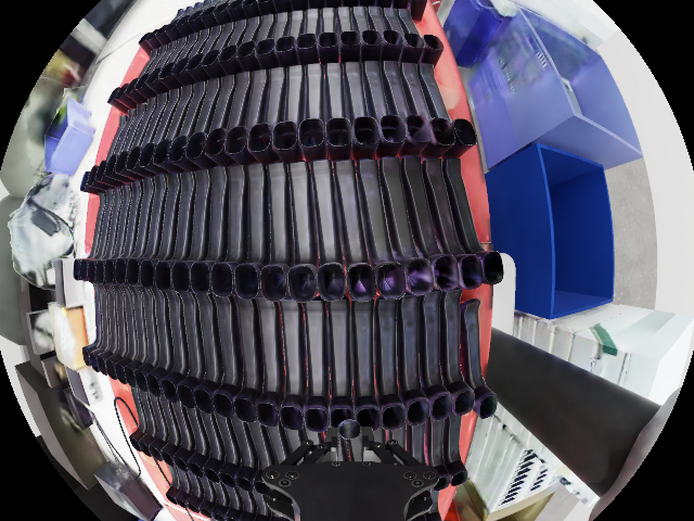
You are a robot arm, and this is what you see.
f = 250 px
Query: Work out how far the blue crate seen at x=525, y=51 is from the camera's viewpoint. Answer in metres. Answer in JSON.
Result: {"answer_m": 0.510}
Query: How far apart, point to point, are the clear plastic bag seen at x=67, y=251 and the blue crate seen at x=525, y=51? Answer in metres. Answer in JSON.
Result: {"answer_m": 1.458}
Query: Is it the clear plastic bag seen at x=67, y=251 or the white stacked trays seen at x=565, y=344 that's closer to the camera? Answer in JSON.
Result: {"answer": "clear plastic bag"}
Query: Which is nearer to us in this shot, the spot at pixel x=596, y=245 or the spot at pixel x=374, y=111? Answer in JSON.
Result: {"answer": "spot at pixel x=374, y=111"}
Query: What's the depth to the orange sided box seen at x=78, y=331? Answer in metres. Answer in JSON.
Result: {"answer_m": 0.238}
